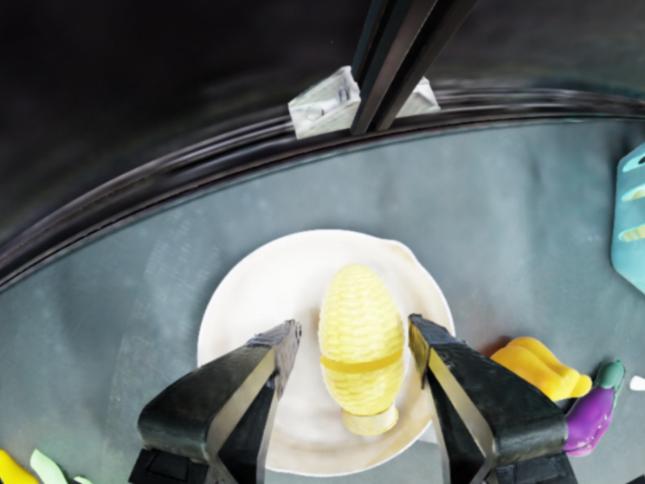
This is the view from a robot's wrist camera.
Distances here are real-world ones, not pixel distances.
Going straight from pixel (x=285, y=184) to pixel (x=587, y=148) covers 24.0 cm.
The actual distance between pixel (x=392, y=418) and pixel (x=493, y=110) is close to 18.1 cm.
The distance between the lens and pixel (x=3, y=261) is 13.3 cm.
The estimated depth of pixel (x=287, y=165) from the camera is 16.5 cm.
Along the camera's viewing axis, pixel (x=493, y=110) is 15.7 cm out.
Along the camera's viewing axis, pixel (x=587, y=148) is 18.3 cm out.
From the viewpoint of this photo, pixel (x=285, y=184) is 16.3 cm away.
From the lens, pixel (x=392, y=418) is about 12.9 cm away.
